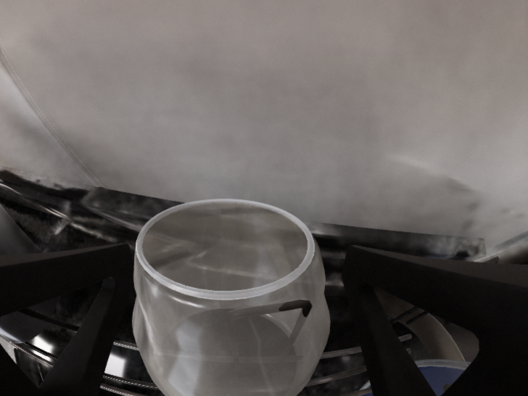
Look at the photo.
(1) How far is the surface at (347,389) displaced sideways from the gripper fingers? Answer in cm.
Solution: right by 9.1 cm
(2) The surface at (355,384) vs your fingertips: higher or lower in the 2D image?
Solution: lower
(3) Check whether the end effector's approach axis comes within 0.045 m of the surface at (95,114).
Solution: no
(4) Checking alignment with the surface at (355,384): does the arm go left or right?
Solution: right
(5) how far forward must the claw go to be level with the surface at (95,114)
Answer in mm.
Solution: 14 mm
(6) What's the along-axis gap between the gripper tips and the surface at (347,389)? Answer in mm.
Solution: 21 mm
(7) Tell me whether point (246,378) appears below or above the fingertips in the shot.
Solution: below
